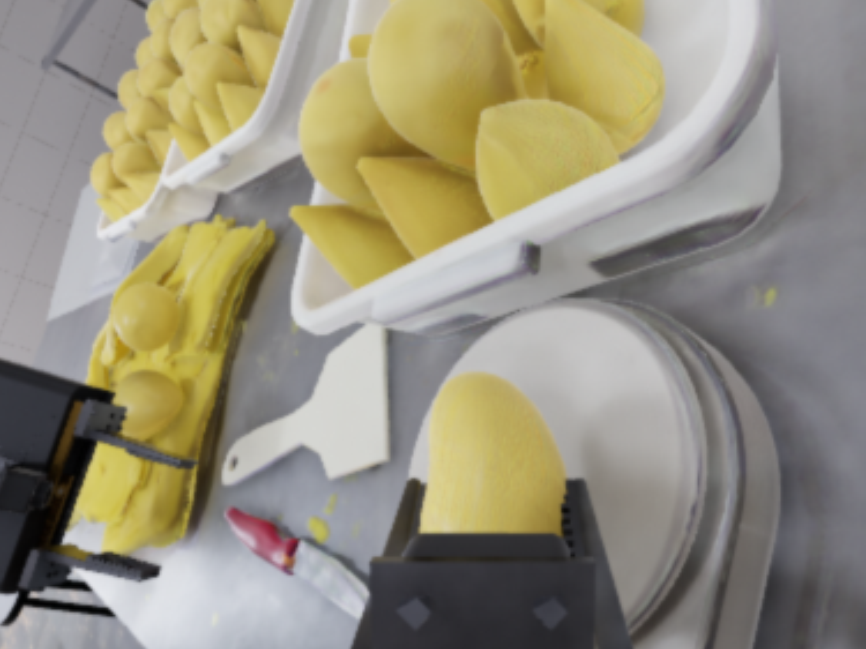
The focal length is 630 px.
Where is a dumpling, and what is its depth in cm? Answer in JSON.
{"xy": [439, 33], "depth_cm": 23.2}
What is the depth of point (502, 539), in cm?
8.9
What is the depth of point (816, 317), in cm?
23.1
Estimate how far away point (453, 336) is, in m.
0.375
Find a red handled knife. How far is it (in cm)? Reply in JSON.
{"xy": [299, 564], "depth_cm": 40.6}
